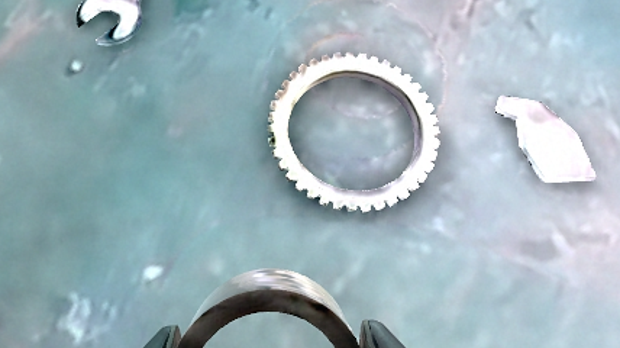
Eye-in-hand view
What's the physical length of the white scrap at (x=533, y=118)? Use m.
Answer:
I'd guess 0.047 m.
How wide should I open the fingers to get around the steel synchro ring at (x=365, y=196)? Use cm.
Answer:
Best guess: 8.0 cm.
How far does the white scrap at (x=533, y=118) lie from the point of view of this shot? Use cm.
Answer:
Maybe 22.7 cm.
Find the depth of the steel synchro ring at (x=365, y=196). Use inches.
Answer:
I'd estimate 8.0 in.
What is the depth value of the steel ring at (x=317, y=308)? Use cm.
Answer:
Approximately 8.8 cm.
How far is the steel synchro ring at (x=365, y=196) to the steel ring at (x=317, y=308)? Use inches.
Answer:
Around 4.6 in.
